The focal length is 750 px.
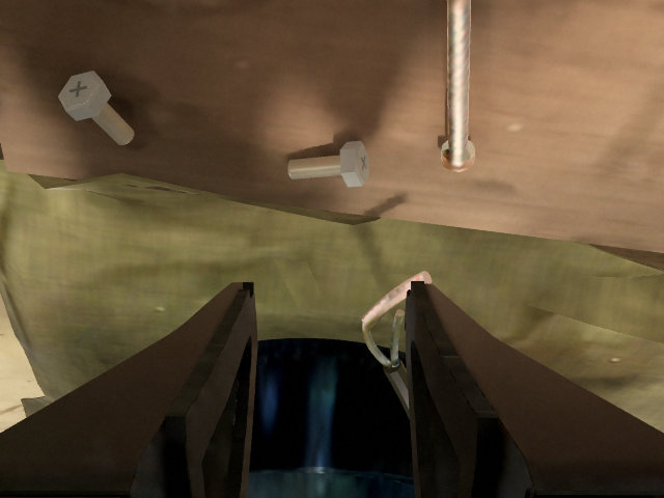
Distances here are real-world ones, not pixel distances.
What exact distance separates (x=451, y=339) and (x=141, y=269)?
0.14m

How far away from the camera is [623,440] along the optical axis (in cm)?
8.6

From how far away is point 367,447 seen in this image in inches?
9.13

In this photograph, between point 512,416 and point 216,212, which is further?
point 216,212

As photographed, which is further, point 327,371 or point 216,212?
point 327,371

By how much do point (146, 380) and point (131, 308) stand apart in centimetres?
15.1

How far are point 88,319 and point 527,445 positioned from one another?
199 millimetres

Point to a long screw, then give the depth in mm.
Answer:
(453, 157), 177 mm

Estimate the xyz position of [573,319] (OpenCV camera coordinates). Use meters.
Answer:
(0.082, 0.024, 0.257)

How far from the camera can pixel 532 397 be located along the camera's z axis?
97mm

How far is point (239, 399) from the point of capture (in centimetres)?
14.3

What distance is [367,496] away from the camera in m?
0.23

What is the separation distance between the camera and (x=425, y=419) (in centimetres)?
14.1

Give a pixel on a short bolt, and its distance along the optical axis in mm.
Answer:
[342,164], 177 mm

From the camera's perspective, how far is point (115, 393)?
9.8cm

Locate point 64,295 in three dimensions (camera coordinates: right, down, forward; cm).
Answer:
(-8.6, 1.5, 24.1)

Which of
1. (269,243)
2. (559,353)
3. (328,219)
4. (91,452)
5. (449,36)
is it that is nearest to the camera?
(91,452)

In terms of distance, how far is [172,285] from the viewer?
23.8 centimetres
